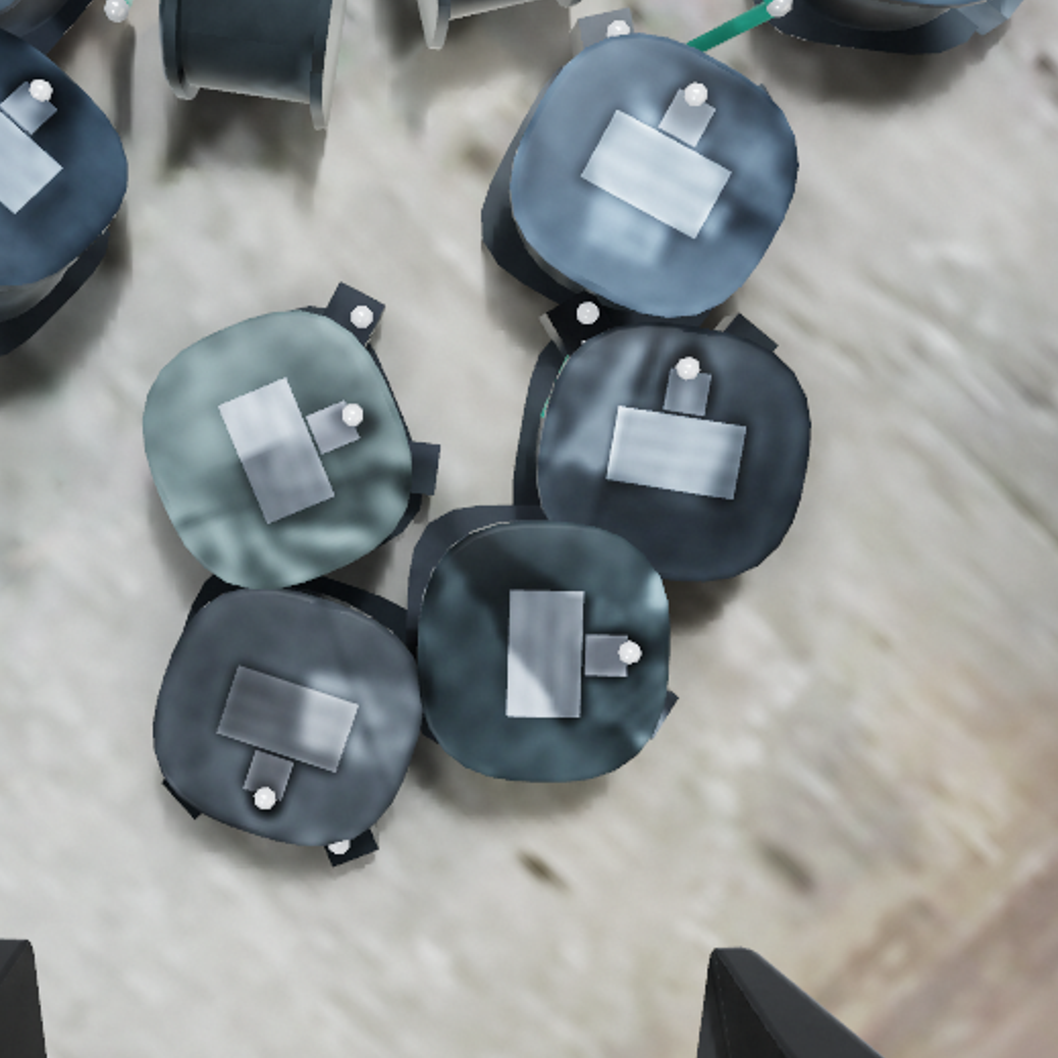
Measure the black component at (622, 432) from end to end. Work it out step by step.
Real size ≈ 4.0 cm
Endpoints: (522, 416), (807, 463)
Apparent size = √((807 − 522)² + (463 − 416)²) = 289 px
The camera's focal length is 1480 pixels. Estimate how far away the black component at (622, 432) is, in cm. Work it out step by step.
Depth = focal length × real size / apparent size = 1480 × 4.0 / 289 = 20.5 cm
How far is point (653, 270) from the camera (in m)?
0.187
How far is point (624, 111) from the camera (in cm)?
18.6
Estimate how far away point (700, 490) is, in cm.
18.9
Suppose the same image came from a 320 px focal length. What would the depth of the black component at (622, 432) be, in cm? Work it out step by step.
Depth = focal length × real size / apparent size = 320 × 4.0 / 289 = 4.4 cm
